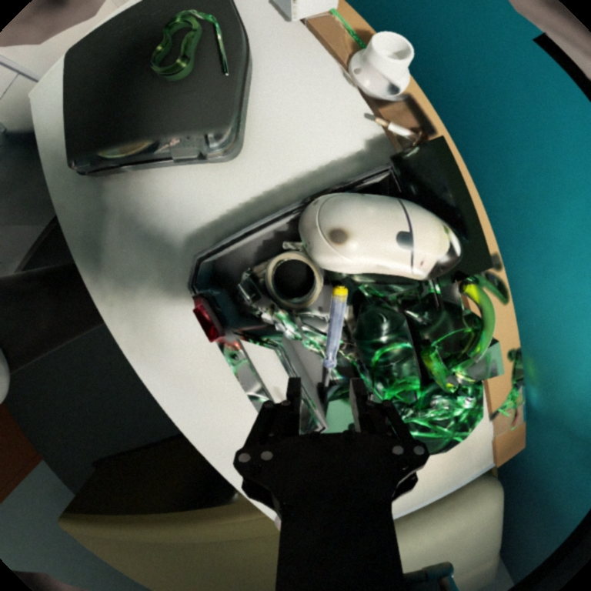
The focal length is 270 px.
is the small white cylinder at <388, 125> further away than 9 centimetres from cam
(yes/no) yes
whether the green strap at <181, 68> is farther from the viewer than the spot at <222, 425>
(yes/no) no
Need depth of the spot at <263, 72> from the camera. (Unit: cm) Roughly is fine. around 22 centimetres
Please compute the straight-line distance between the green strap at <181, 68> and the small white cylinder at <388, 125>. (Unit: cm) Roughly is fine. around 19 centimetres
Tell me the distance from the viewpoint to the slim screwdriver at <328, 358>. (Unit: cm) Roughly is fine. around 26 centimetres
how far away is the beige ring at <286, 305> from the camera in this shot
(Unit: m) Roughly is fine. around 0.23 metres
